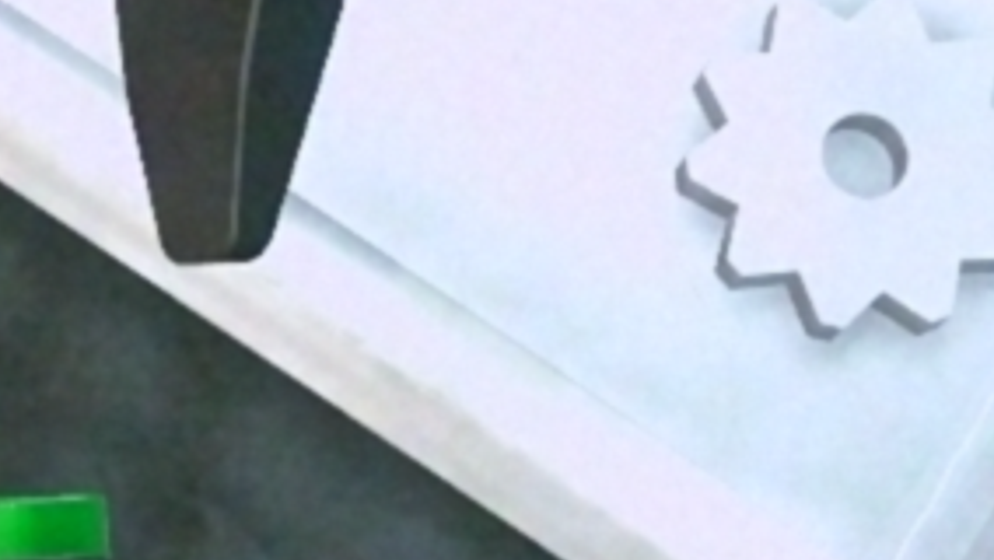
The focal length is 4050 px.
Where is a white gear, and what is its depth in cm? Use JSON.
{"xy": [873, 57], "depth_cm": 60.2}
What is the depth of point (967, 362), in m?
0.600
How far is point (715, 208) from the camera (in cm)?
60.1
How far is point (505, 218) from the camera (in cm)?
60.2
